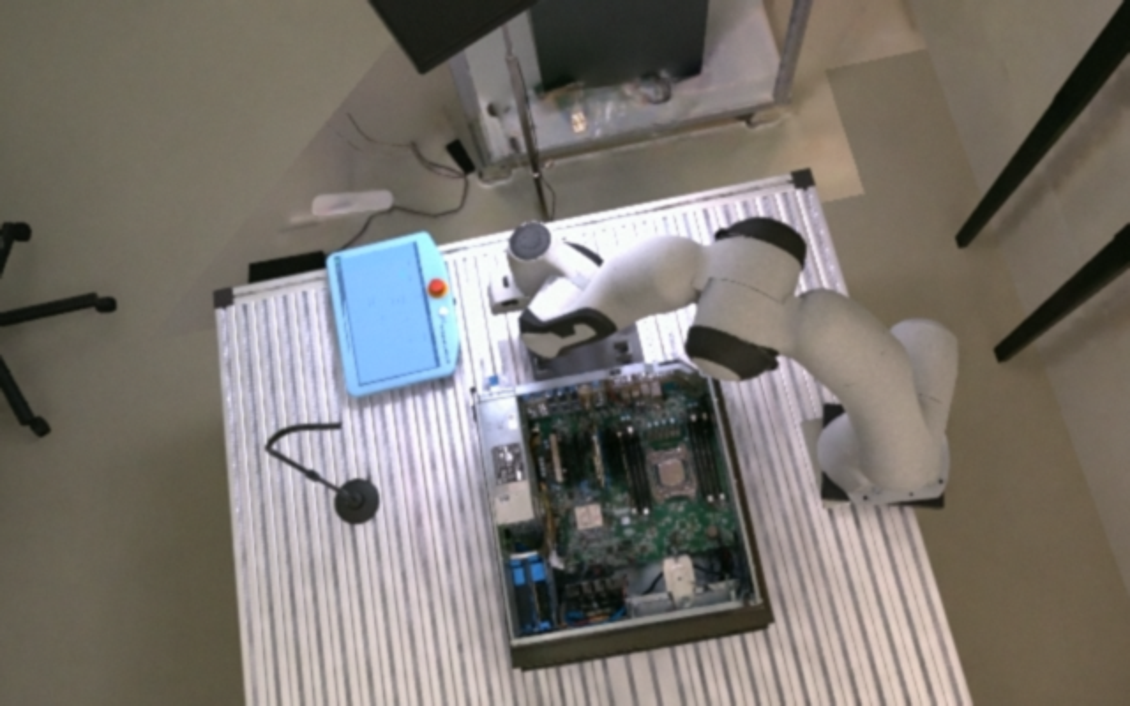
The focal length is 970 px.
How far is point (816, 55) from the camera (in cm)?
276.9
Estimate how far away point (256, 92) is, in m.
2.872
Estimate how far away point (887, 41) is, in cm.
276.6
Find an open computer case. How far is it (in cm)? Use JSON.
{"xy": [611, 533], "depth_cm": 170.3}
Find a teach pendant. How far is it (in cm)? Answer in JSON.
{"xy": [387, 348], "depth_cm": 182.4}
